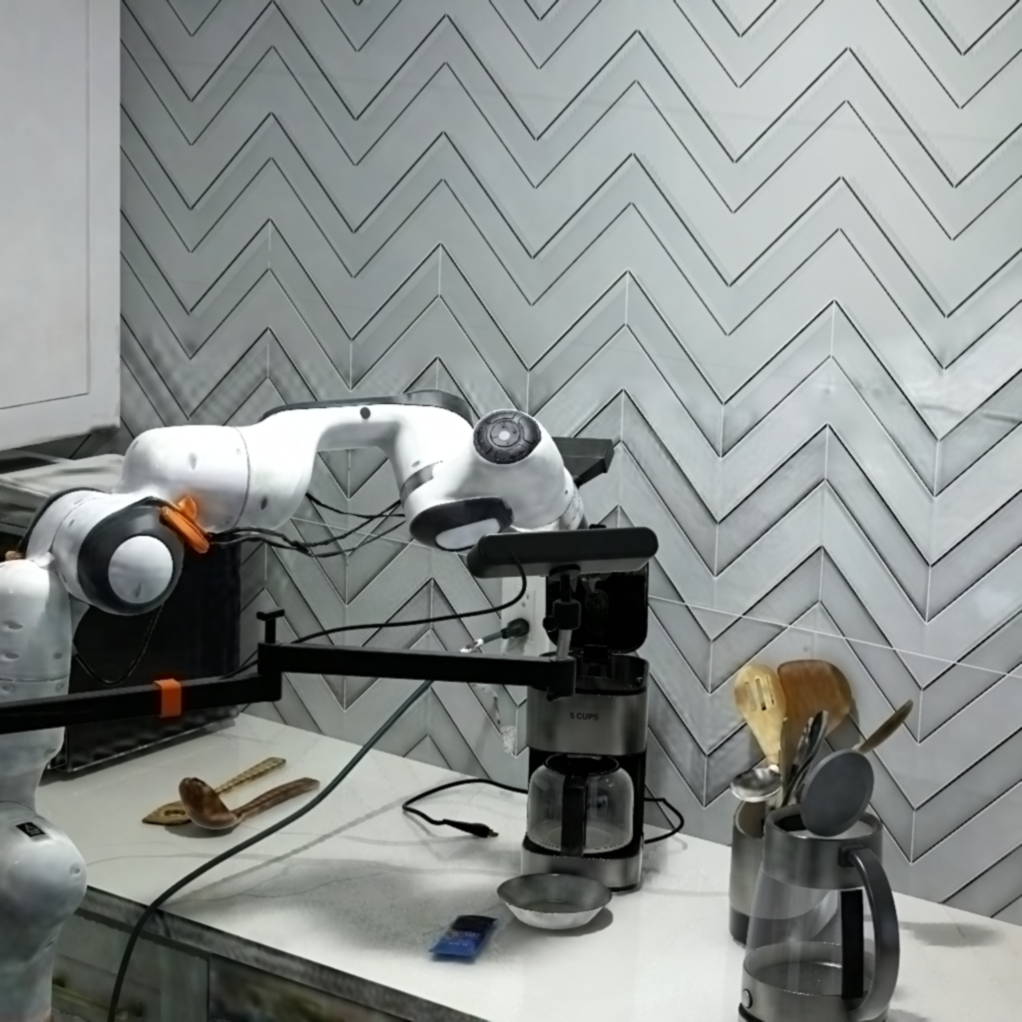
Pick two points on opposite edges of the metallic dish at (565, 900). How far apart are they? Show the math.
True size ≈ 12.4 cm
Opposite edges: (502, 901), (610, 901)
Size in the image = 610 - 502 = 108 px
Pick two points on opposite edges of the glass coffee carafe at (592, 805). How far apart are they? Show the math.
True size ≈ 12.4 cm
Opposite edges: (528, 804), (632, 807)
Size in the image = √((632 - 528)² + (807 - 804)²) = 104 px
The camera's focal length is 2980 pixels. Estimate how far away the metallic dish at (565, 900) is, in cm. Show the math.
Depth = focal length × true size / size in the image = 2980 × 12.4 / 108 = 342.1 cm
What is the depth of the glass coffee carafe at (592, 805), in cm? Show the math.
Depth = focal length × true size / size in the image = 2980 × 12.4 / 104 = 355.3 cm
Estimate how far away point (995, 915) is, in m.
3.472
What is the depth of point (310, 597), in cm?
407.4
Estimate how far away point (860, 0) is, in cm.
339.2
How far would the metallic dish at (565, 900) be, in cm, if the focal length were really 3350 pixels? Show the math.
Depth = focal length × true size / size in the image = 3350 × 12.4 / 108 = 384.6 cm
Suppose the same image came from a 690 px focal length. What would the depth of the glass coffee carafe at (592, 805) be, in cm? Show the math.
Depth = focal length × true size / size in the image = 690 × 12.4 / 104 = 82.3 cm
